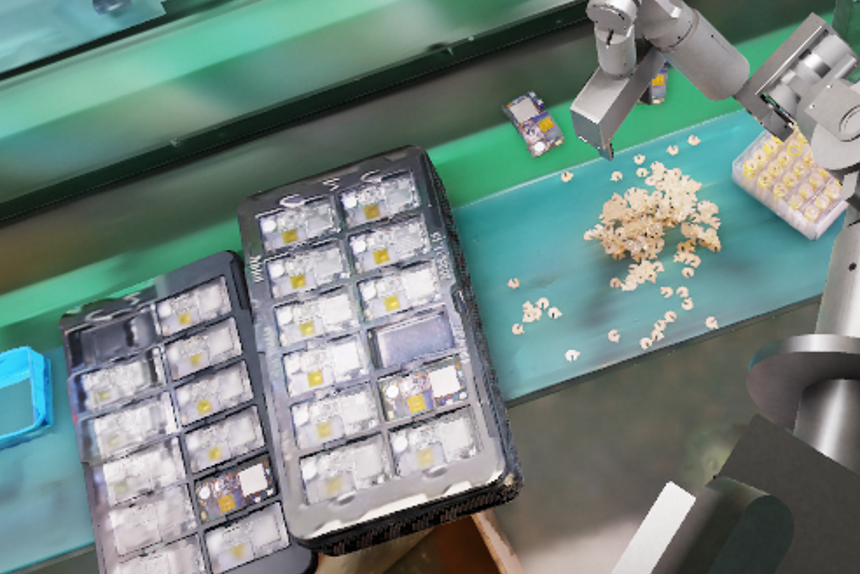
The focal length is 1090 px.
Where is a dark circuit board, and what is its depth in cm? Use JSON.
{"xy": [420, 391], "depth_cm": 166.4}
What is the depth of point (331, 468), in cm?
163.6
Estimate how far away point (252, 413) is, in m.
1.81
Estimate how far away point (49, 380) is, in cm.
192.9
